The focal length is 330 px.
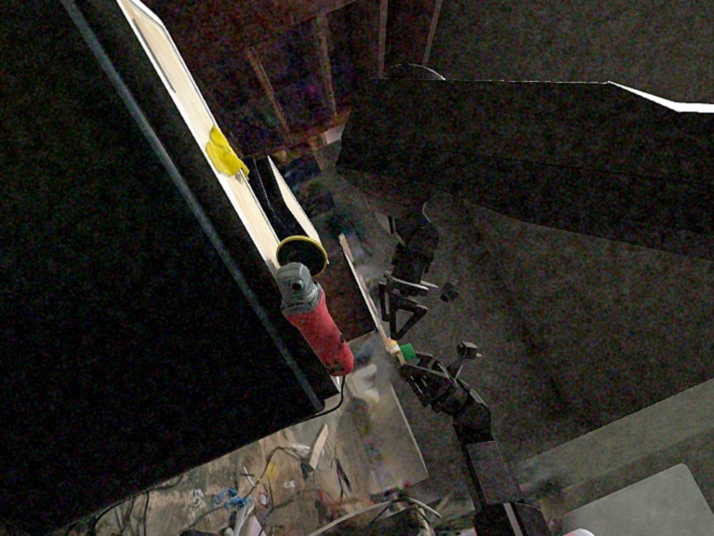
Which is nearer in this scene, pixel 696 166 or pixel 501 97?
pixel 696 166

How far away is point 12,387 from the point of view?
1.808ft

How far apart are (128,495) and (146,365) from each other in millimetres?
327

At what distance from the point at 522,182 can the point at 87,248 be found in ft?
1.902

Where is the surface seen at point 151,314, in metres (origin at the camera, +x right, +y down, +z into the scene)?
(-0.338, 0.076, 0.545)

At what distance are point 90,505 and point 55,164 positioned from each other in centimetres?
66.9

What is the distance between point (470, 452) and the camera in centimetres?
61.5

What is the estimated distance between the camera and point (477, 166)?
0.838ft

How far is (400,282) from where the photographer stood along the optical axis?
56.2 centimetres

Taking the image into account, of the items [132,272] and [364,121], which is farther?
[132,272]

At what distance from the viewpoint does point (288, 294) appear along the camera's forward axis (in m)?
0.558

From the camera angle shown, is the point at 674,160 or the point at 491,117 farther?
the point at 491,117

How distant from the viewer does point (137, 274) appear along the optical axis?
518 millimetres

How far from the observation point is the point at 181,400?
61.4cm

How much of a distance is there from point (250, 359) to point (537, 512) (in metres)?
0.558

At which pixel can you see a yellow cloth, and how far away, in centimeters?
[225,154], 57.7 centimeters

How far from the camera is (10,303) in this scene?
50.3cm

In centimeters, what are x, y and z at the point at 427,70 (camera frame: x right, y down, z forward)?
(6.4, -17.9, 30.1)
